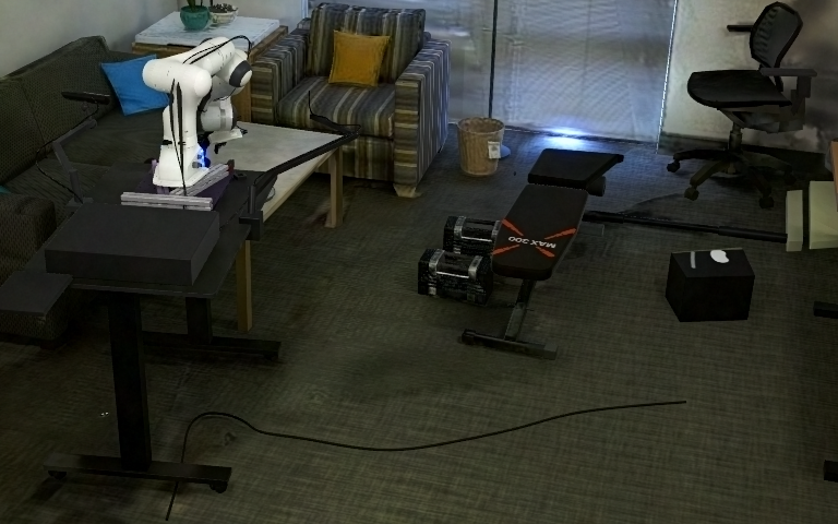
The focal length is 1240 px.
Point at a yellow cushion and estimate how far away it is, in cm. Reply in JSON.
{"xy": [354, 54], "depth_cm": 632.2}
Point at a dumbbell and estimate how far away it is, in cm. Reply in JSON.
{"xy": [437, 277], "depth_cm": 524.6}
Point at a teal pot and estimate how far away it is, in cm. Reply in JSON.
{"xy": [191, 21], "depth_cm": 627.6}
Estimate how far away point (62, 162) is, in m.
4.165
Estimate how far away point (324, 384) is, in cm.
463.0
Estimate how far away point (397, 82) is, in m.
5.936
